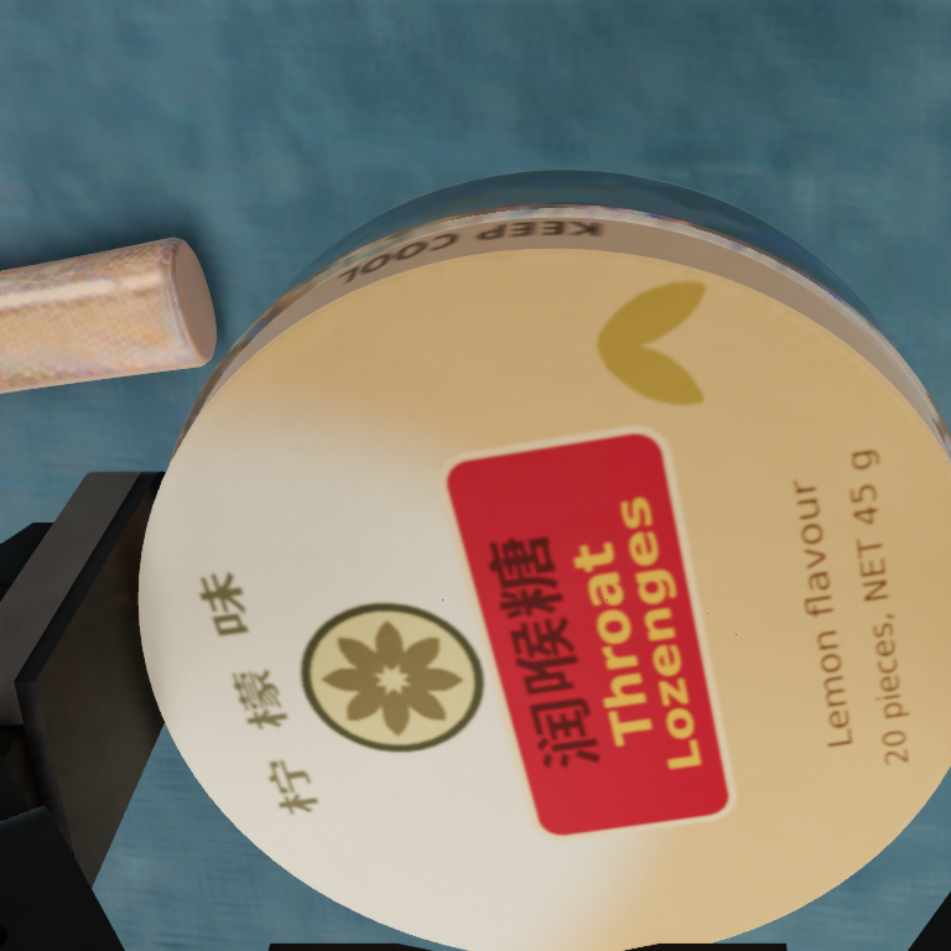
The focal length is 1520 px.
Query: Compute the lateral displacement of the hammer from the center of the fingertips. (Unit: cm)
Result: Left by 10.9 cm.
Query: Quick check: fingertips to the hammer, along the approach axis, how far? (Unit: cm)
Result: 15.5 cm.
